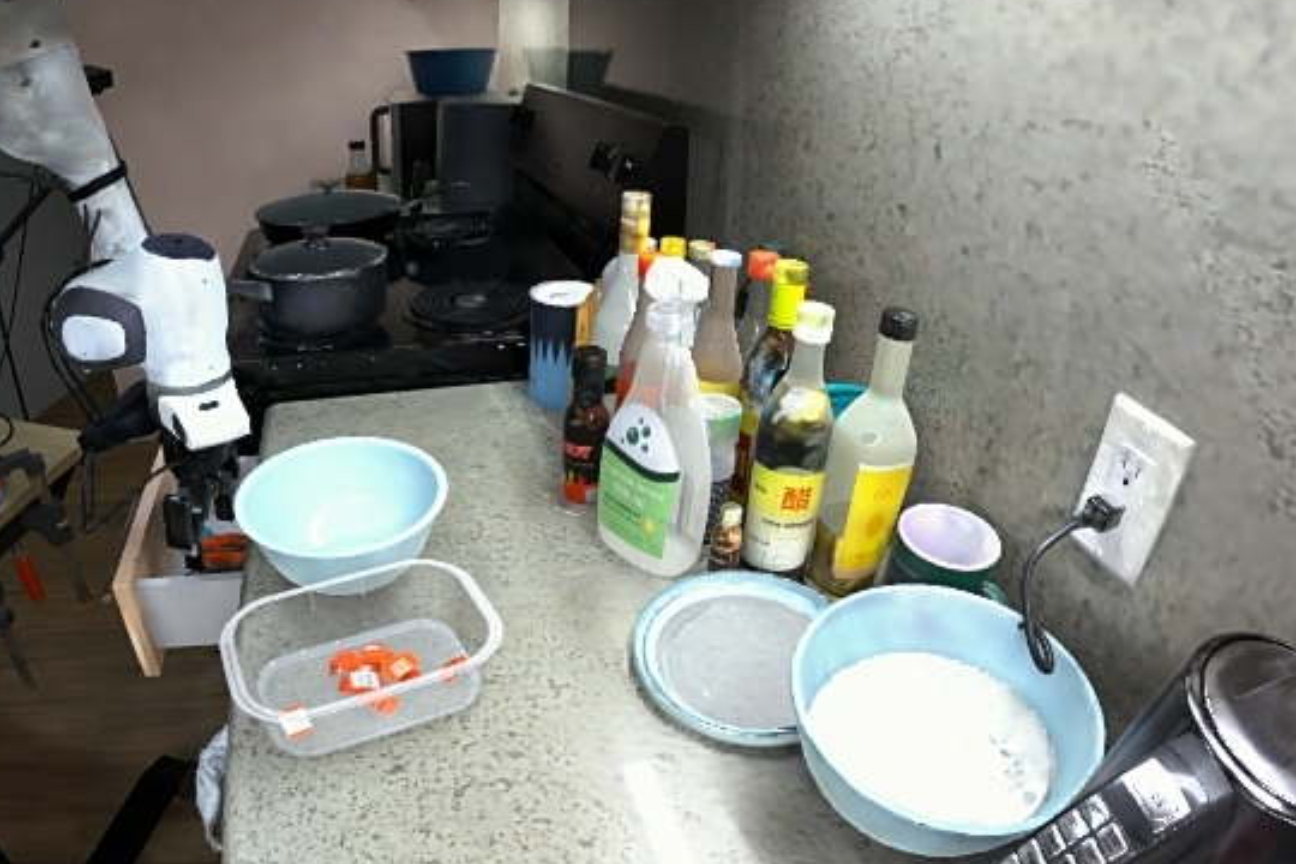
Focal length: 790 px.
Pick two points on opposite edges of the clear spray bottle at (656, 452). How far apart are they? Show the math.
True size: about 9.6 cm
Edge pixels: (602, 447), (710, 458)
Apparent size = sqrt((710 - 602)^2 + (458 - 447)^2) = 109 px
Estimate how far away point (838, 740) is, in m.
0.479
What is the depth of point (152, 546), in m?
0.795
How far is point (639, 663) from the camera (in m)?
0.579
